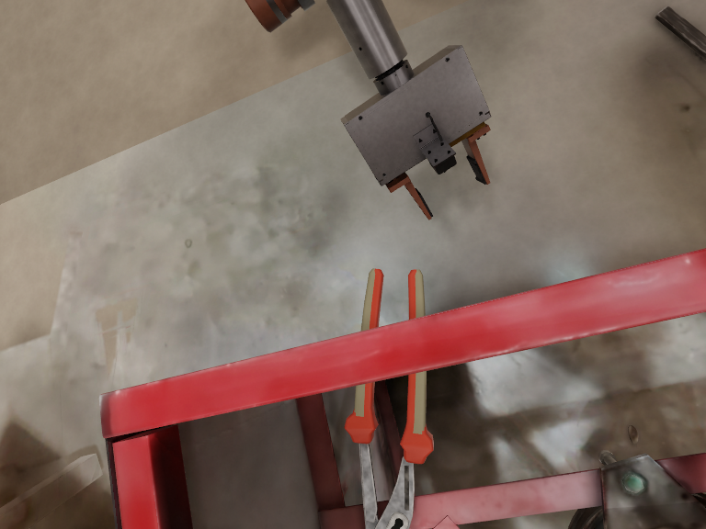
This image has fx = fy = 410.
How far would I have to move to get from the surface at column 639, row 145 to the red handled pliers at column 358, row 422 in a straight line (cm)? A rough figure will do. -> 69 cm
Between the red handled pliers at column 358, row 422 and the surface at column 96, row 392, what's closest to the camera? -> The red handled pliers at column 358, row 422
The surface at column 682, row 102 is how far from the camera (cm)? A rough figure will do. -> 70 cm
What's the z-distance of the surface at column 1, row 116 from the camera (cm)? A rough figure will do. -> 118 cm
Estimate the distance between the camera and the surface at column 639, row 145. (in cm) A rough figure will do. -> 71 cm
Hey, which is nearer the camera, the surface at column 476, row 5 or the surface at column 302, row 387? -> The surface at column 302, row 387
